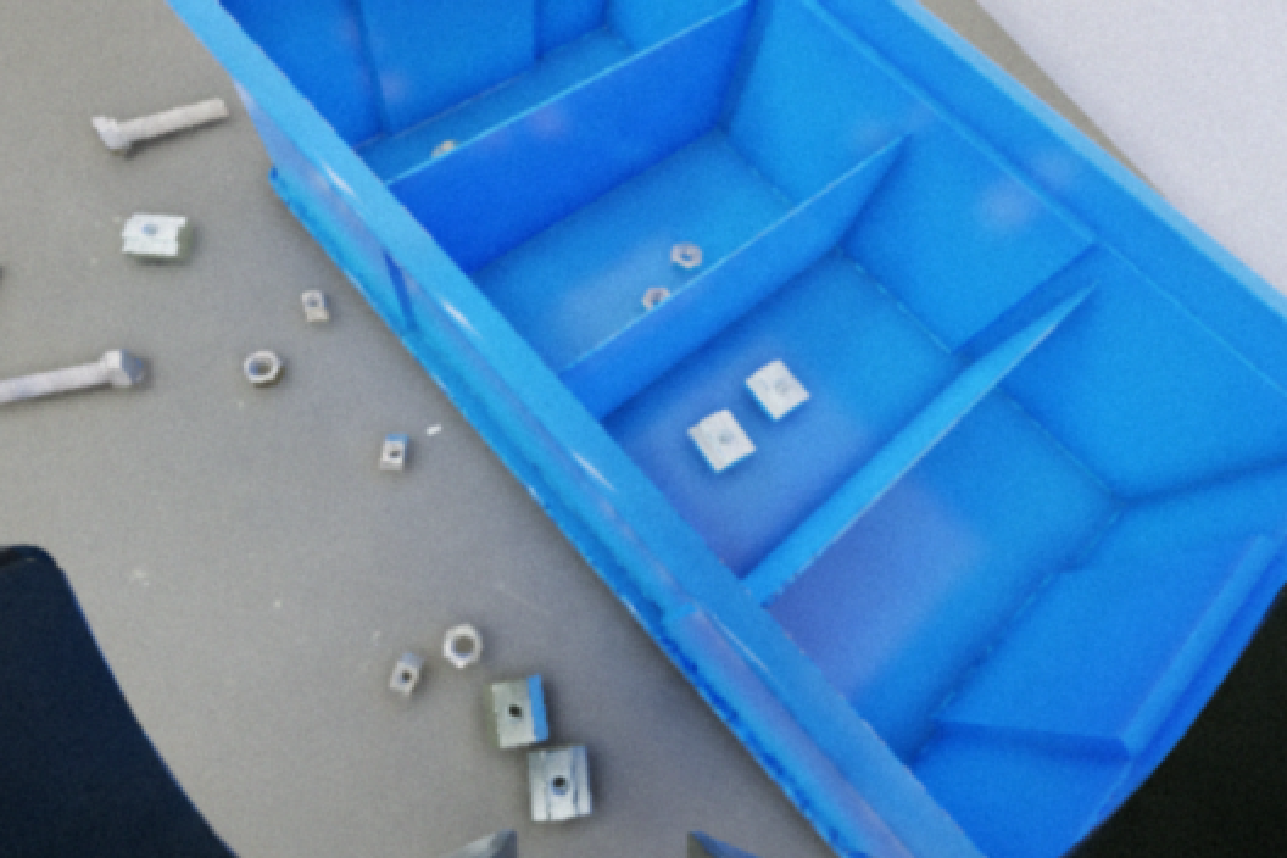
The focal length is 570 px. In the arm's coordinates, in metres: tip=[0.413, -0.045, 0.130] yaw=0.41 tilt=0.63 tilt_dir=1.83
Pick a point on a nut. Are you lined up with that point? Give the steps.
Nut: pixel (569, 808)
Going straight down, the gripper lands at: (574, 768)
Offset right in the picture ≈ -0.001 m
Offset up in the picture ≈ -0.010 m
Picture right, in the arm's axes = (cos(yaw), sin(yaw)) = (cos(0.41), sin(0.41)) = (0.917, 0.399)
Picture up, in the arm's axes = (-sin(yaw), cos(yaw)) = (-0.399, 0.917)
Move = offset right * picture right + offset up * picture up = -0.001 * (0.917, 0.399) + (-0.010) * (-0.399, 0.917) = (0.003, -0.010) m
Target = tip + move = (0.413, -0.045) + (0.003, -0.010) = (0.416, -0.055) m
Distance to move = sqrt(0.003^2 + (-0.010)^2) = 0.010 m
Lined up (within 0.02 m)? 0.010 < 0.02, so yes
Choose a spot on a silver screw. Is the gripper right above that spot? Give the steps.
Silver screw: pixel (123, 371)
Going straight down, the gripper lands at: (574, 768)
Offset right in the picture ≈ -0.160 m
Offset up in the picture ≈ 0.128 m
Picture right, in the arm's axes = (cos(yaw), sin(yaw)) = (cos(0.41), sin(0.41)) = (0.917, 0.399)
Picture up, in the arm's axes = (-sin(yaw), cos(yaw)) = (-0.399, 0.917)
Move = offset right * picture right + offset up * picture up = -0.160 * (0.917, 0.399) + 0.128 * (-0.399, 0.917) = (-0.198, 0.054) m
Target = tip + move = (0.413, -0.045) + (-0.198, 0.054) = (0.215, 0.009) m
Distance to move = sqrt((-0.198)^2 + 0.054^2) = 0.205 m
Lined up (within 0.02 m)? 0.205 >= 0.02, so no
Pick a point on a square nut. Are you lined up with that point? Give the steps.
Square nut: pixel (152, 230)
Going straight down, the gripper lands at: (574, 768)
Offset right in the picture ≈ -0.168 m
Offset up in the picture ≈ 0.194 m
Picture right, in the arm's axes = (cos(yaw), sin(yaw)) = (cos(0.41), sin(0.41)) = (0.917, 0.399)
Picture up, in the arm's axes = (-sin(yaw), cos(yaw)) = (-0.399, 0.917)
Move = offset right * picture right + offset up * picture up = -0.168 * (0.917, 0.399) + 0.194 * (-0.399, 0.917) = (-0.231, 0.111) m
Target = tip + move = (0.413, -0.045) + (-0.231, 0.111) = (0.182, 0.066) m
Distance to move = sqrt((-0.231)^2 + 0.111^2) = 0.256 m
Lined up (within 0.02 m)? 0.256 >= 0.02, so no
